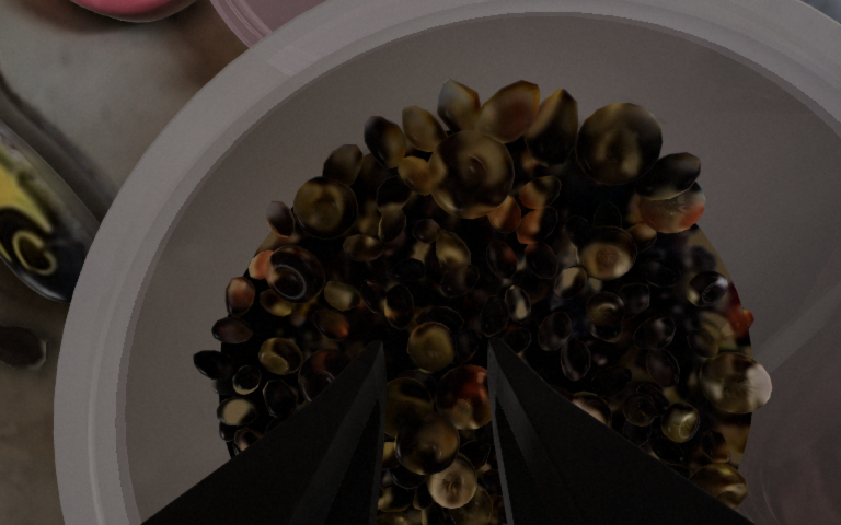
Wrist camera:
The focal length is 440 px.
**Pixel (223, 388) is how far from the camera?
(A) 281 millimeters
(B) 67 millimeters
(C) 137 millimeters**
(C) 137 millimeters

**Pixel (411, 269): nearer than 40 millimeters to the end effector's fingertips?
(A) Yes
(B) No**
(A) Yes

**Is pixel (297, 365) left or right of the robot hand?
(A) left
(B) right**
(A) left

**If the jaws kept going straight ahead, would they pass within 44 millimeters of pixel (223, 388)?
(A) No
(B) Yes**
(A) No

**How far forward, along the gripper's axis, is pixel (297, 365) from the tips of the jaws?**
6 millimeters

